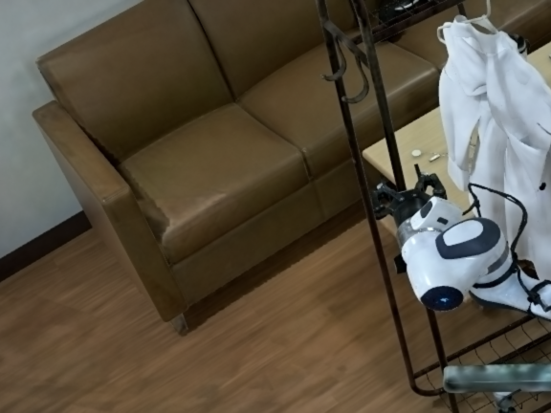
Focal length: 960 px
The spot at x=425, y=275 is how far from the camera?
About 1.64 meters.
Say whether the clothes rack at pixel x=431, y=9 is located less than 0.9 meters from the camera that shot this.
No.
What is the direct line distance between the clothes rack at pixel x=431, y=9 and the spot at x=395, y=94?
About 1.60 meters.
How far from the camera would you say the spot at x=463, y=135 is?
About 2.26 meters.
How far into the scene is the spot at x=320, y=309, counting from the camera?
About 3.33 meters.
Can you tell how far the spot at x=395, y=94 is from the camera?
About 3.35 meters.
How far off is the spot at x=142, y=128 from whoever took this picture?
About 3.52 meters.
